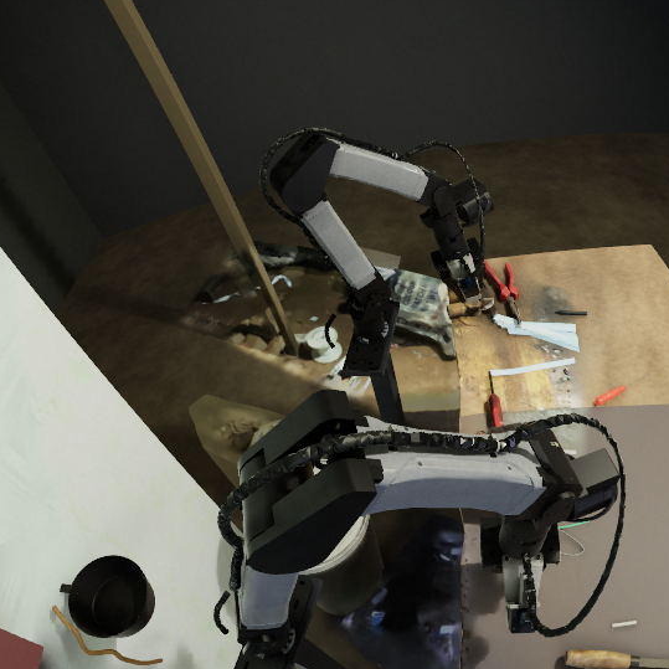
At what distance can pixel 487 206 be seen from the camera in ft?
2.824

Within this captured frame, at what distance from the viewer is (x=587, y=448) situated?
703 millimetres

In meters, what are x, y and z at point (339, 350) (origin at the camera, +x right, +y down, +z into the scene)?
(0.021, 0.068, 2.058)

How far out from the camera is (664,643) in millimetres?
453

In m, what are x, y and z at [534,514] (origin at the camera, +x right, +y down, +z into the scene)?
(0.192, 0.157, 0.404)

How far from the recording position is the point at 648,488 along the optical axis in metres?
0.624

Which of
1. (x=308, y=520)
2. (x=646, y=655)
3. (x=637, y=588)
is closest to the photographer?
(x=308, y=520)

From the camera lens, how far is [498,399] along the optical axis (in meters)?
0.798

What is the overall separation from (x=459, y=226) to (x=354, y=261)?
0.217m

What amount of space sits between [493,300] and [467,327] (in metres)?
0.080

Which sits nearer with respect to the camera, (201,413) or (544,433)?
(544,433)

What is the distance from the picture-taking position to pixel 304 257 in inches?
99.57

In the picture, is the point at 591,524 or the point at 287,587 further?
the point at 591,524

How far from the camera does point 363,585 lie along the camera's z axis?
3.669ft

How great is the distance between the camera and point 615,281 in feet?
3.159

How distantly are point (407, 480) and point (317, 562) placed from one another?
0.100 metres

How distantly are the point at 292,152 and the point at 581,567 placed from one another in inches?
30.04
